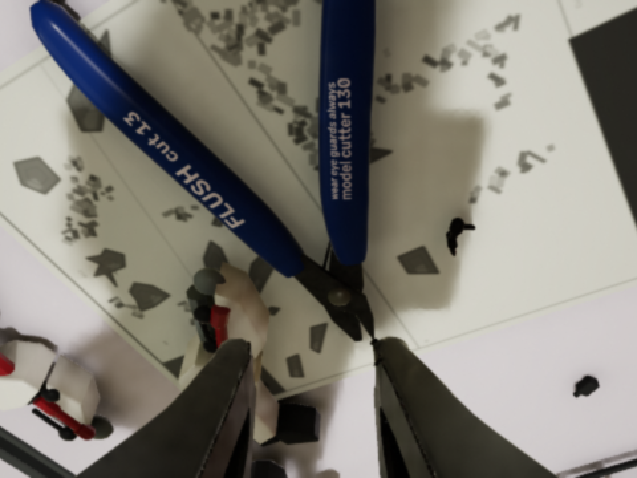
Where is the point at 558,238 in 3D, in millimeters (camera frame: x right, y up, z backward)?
(68, 0, -191)

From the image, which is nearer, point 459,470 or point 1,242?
point 459,470

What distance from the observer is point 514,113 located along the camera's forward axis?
0.17 meters

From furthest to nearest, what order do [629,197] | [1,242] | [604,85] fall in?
[1,242] → [629,197] → [604,85]

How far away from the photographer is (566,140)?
17.0 centimetres

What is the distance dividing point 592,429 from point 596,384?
0.03 m

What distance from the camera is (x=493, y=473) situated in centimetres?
7.4

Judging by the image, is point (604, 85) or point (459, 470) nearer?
point (459, 470)

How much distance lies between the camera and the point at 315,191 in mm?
185

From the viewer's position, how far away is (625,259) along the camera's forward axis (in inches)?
7.66

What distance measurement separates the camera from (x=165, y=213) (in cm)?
19.3

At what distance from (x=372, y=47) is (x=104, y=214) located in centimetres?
9.4

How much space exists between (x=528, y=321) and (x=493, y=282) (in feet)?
0.08

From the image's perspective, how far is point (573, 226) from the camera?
0.19 metres

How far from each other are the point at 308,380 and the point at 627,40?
0.487ft

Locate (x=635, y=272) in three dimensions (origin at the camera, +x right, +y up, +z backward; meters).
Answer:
(0.094, -0.010, -0.197)

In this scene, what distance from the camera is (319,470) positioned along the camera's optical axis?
28.1 centimetres
